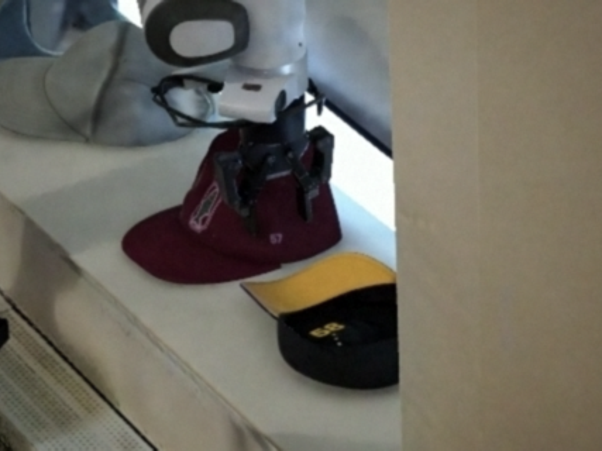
Checking: how far is the surface at 315,283 from my camera right now?
That's 10.3 feet.

Checking: how far is the surface at 378,85 from my camera right now?
That's 10.8 feet.

Checking: how far is the surface at 301,168 from my camera right now?
That's 10.3 feet.

Checking: how far is the surface at 323,162 from my camera right now?
That's 10.3 feet.

Checking: how far is the surface at 363,302 from my camera right now?
That's 10.2 feet.

Checking: how far is the surface at 296,178 from my camera right now?
That's 10.4 feet.

Distance of the surface at 285,141 from the lens?
Its depth is about 10.1 feet.

Checking: how far is the surface at 285,141 from the surface at 301,168?
Roughly 0.2 feet.

